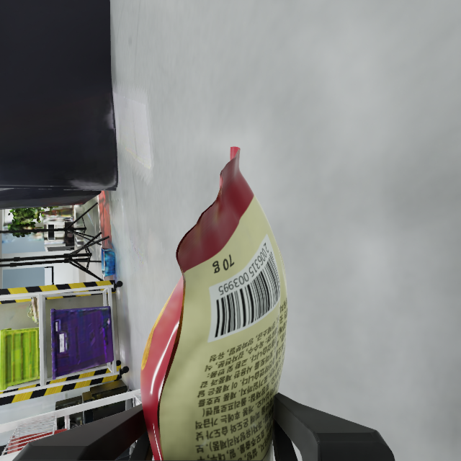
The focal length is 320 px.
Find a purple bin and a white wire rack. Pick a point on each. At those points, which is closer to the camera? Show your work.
Purple bin: at (91, 348), depth: about 175.9 cm
White wire rack: at (15, 425), depth: about 71.8 cm
Compare the depths: 71.8 < 175.9
Closer to the camera: white wire rack
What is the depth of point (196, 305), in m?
0.098
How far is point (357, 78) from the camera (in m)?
0.371
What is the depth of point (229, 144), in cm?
66.2
